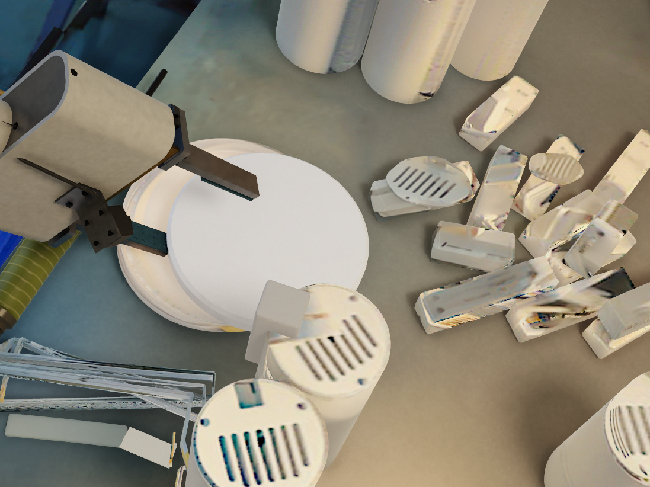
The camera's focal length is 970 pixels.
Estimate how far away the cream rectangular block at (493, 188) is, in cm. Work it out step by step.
Physical size ≈ 3.5 cm
Endpoints: (481, 184), (514, 196)
Size in the image = √((514 − 481)² + (196 − 184)²) = 35 px
Distance from the camera = focal length × physical size / size in the image = 970 × 3.5 / 35 = 97.0 cm
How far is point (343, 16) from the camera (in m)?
0.900
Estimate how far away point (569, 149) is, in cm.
95.2
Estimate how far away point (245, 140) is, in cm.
87.5
